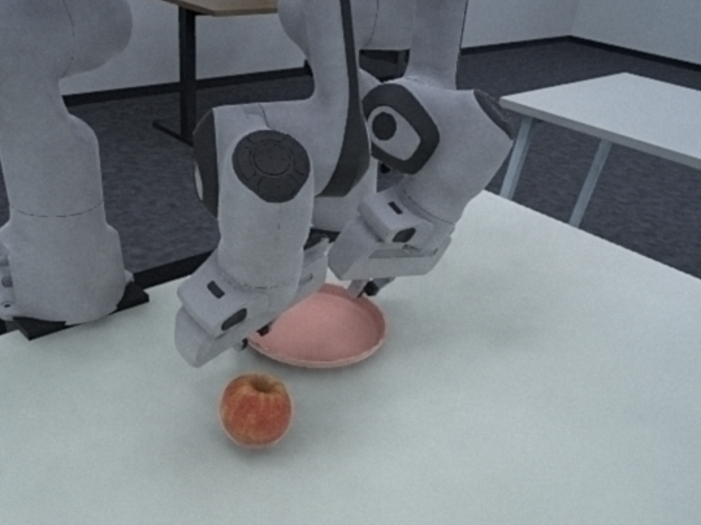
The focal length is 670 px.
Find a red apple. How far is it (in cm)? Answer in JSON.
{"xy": [268, 406], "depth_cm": 66.6}
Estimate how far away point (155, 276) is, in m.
1.36
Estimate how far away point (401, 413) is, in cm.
77.2
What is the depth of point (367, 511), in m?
0.65
